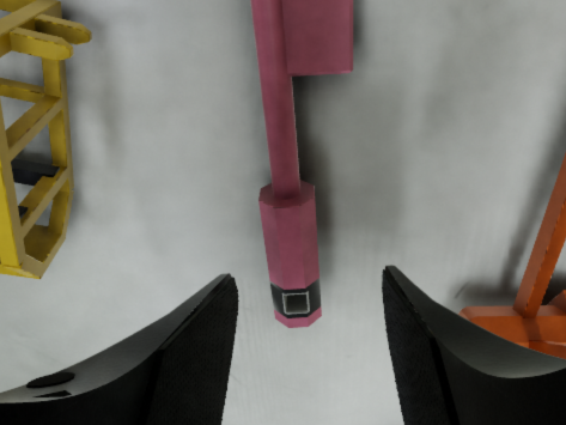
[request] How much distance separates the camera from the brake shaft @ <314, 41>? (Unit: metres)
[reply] 0.136 metres
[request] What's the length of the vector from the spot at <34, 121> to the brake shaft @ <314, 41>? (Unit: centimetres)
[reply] 8.4 centimetres
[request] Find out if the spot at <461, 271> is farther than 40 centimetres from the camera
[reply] no
